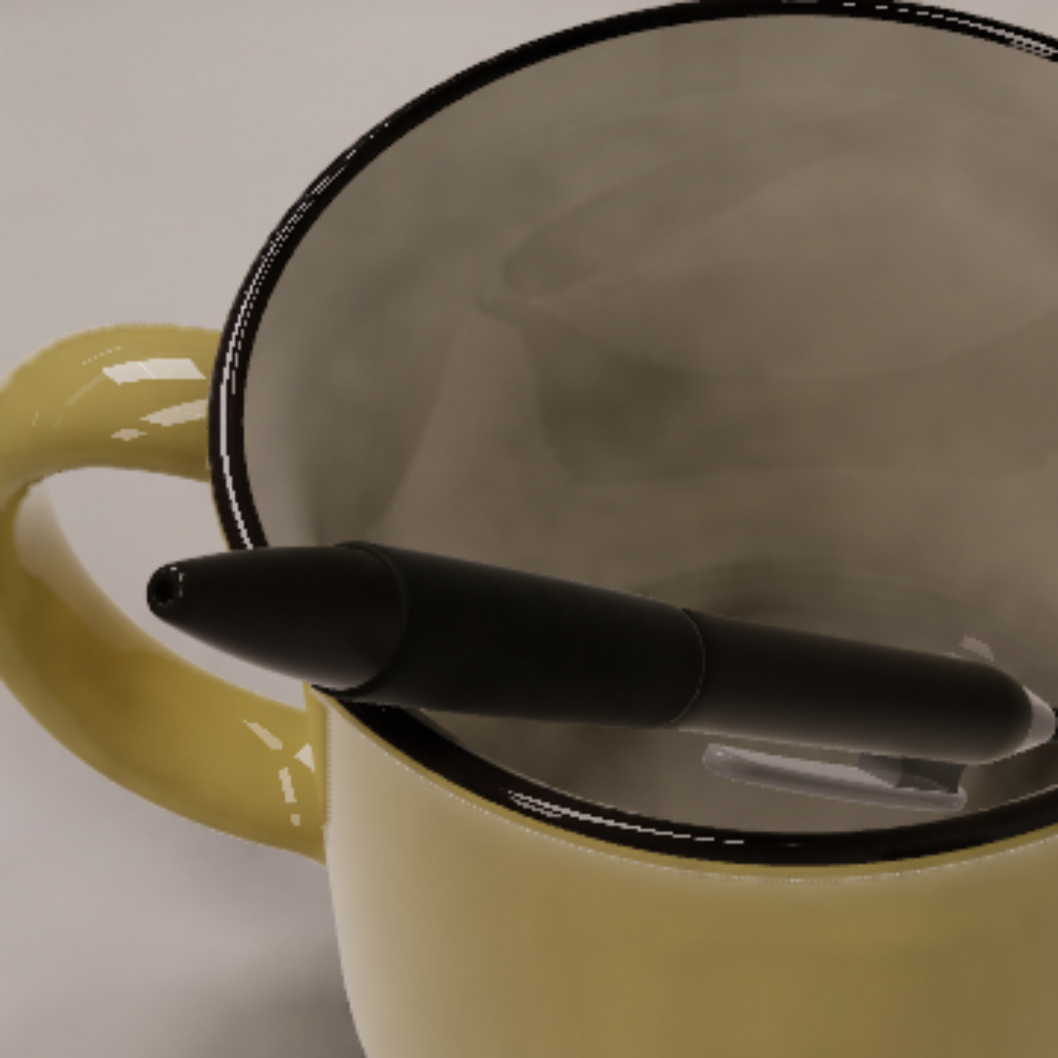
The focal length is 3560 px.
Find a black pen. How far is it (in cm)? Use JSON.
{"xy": [412, 612], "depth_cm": 25.7}
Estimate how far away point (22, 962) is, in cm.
35.5
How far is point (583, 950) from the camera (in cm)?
28.1
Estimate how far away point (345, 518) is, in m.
0.311
